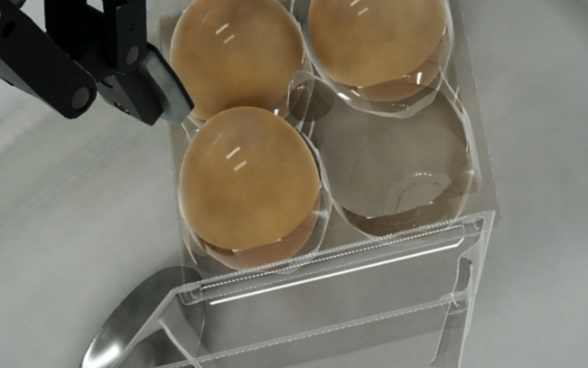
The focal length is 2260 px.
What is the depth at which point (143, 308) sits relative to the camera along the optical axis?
0.747 m

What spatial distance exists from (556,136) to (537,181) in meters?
0.018

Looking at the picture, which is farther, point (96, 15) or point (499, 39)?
point (499, 39)

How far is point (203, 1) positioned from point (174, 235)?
0.088m

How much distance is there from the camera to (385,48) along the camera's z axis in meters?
0.717

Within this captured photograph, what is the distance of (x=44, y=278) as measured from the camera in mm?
779

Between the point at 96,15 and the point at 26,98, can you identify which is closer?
the point at 96,15

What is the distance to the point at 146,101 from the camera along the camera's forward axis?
59.4cm

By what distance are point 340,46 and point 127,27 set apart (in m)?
0.168

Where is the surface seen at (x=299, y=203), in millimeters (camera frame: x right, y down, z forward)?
(2, 6, 712)

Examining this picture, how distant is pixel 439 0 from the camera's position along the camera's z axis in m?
0.734

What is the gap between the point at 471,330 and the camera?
2.377ft

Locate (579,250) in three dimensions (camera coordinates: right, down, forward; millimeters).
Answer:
(92, 21, 727)

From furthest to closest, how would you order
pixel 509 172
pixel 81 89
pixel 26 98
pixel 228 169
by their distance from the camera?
pixel 26 98 > pixel 509 172 > pixel 228 169 > pixel 81 89

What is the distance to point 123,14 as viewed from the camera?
557 mm

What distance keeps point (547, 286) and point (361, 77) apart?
9.0cm

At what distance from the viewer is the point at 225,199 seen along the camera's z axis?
2.308 feet
